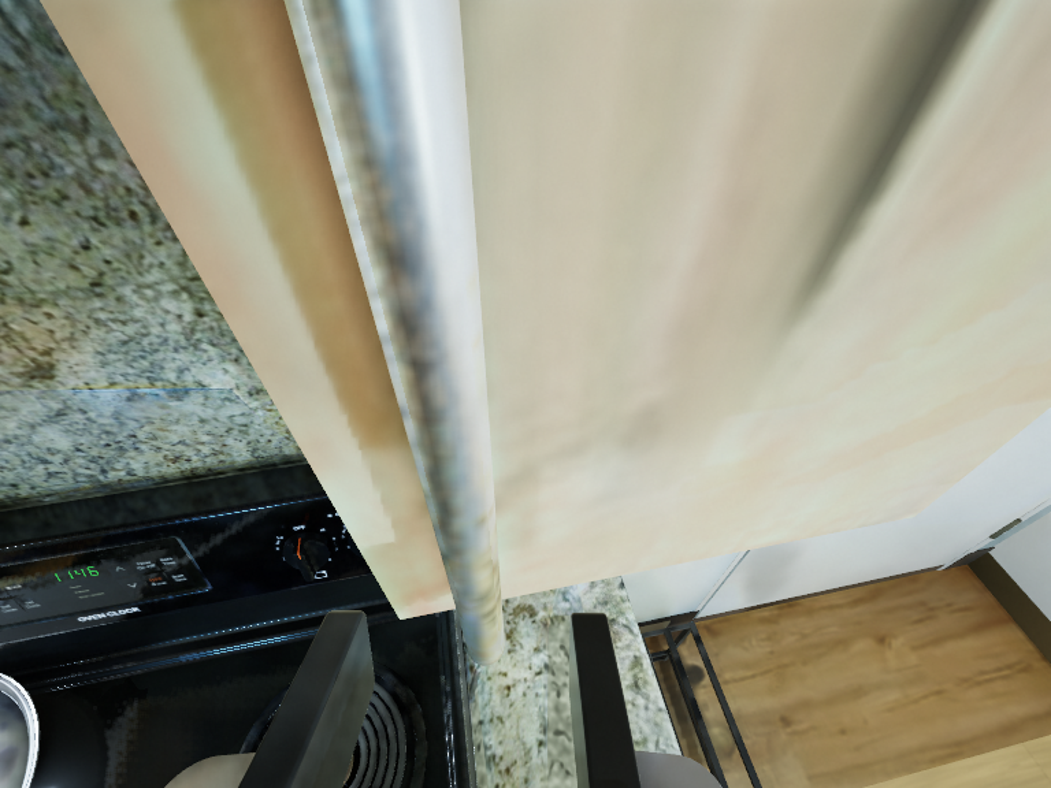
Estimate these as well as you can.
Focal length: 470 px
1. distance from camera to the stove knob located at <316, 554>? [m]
0.540
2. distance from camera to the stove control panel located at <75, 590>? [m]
0.521
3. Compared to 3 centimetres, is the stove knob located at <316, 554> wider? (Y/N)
Y.
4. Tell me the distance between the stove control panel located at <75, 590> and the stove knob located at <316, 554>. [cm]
25.8
